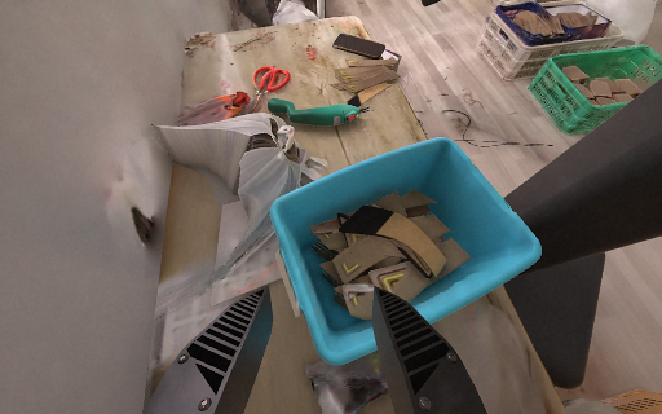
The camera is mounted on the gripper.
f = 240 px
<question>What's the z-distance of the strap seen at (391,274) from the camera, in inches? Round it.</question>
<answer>~14 inches</answer>
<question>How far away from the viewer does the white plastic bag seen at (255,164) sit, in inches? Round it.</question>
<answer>~16 inches</answer>
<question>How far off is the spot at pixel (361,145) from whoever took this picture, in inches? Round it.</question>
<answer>~24 inches</answer>
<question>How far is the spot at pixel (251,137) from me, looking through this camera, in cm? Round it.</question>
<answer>~44 centimeters</answer>
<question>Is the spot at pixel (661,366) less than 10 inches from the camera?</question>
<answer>no</answer>
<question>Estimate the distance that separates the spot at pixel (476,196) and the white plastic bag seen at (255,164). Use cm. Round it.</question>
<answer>~36 centimeters</answer>
